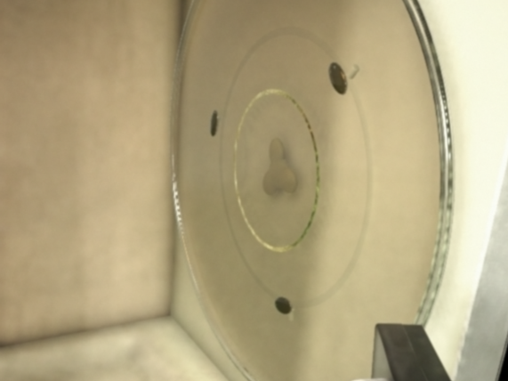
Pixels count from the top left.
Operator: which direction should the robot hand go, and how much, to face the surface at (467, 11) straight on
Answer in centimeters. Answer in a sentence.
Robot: 3.7 cm to the right and 9.3 cm up should do it.
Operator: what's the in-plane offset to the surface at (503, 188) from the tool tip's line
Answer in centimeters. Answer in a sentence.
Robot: The offset is 4.9 cm to the right and 3.2 cm up.
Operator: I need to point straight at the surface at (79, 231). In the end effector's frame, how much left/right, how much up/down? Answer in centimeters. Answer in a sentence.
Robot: The sideways and vertical offset from the gripper's axis to the surface at (79, 231) is 17.2 cm to the left and 3.9 cm down.
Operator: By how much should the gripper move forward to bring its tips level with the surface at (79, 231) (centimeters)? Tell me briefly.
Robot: Looks like 27.0 cm.
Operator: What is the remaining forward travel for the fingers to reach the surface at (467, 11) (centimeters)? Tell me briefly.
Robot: Estimated 8.8 cm.
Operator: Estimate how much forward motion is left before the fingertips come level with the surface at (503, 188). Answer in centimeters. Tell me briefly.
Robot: Estimated 6.8 cm.
